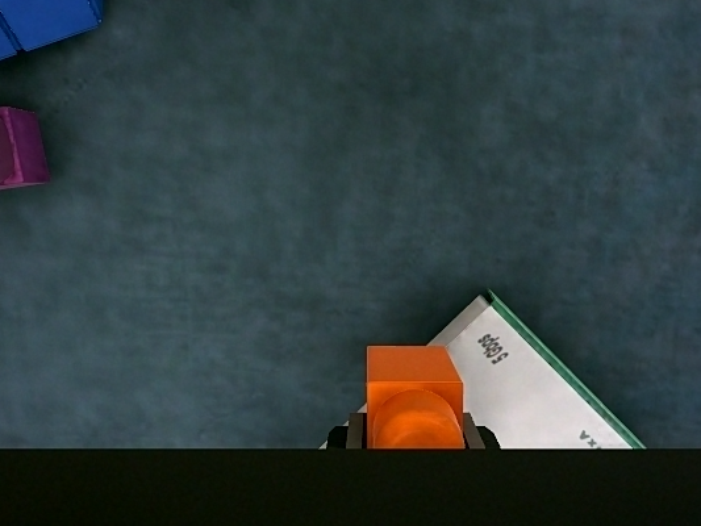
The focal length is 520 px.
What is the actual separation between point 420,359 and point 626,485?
6.22 inches

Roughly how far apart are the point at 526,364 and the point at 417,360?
6.1 cm

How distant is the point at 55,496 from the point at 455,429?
134 mm

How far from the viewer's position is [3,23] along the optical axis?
206mm

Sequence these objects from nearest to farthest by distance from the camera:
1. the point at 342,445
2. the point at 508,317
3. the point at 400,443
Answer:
the point at 400,443
the point at 342,445
the point at 508,317

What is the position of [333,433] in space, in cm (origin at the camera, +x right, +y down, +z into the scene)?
(-0.6, 5.9, 18.4)

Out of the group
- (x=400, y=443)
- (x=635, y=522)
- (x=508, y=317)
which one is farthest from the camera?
(x=508, y=317)

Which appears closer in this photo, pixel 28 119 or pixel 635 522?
pixel 635 522

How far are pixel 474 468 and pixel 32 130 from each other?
25.5cm

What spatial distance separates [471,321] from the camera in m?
0.22

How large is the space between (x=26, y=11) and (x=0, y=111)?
4.1 cm

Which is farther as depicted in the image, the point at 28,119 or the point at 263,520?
the point at 28,119

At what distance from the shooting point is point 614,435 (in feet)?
0.73

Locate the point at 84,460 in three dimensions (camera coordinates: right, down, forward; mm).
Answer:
(-18, 13, 36)

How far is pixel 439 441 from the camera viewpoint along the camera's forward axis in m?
0.15

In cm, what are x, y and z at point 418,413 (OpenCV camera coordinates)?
(2.0, 4.3, 15.1)

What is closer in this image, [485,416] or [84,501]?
[84,501]

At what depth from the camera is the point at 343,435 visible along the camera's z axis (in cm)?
18.2

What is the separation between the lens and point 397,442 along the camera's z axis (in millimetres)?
150

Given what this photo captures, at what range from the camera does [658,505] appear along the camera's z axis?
3.0 centimetres

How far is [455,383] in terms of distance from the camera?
0.17 m

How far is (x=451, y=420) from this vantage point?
0.503 feet

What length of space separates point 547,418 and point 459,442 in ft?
0.30
